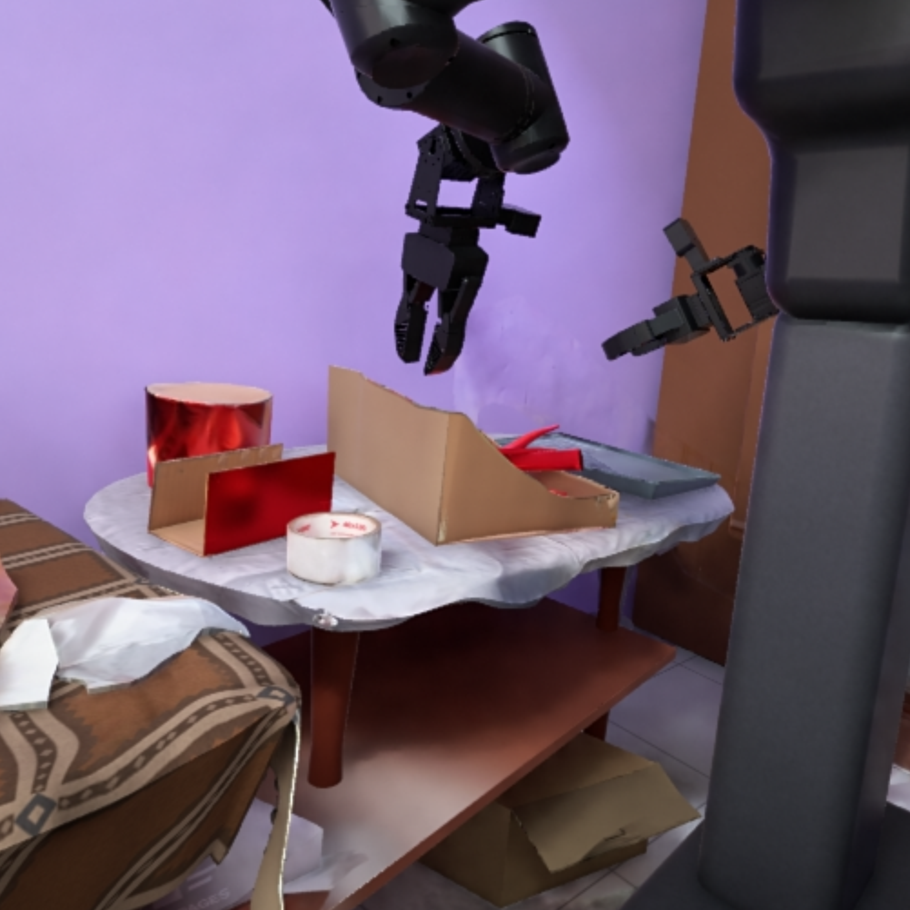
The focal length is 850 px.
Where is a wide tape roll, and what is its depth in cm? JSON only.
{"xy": [316, 549], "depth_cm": 74.9}
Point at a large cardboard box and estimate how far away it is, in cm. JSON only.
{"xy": [404, 440], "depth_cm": 92.4}
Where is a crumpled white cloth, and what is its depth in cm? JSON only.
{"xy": [140, 649], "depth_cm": 60.5}
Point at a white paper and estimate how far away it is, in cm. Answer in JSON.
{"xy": [33, 667], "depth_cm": 57.1}
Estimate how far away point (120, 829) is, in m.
0.49
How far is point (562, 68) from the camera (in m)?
1.54
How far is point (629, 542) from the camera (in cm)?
97.8
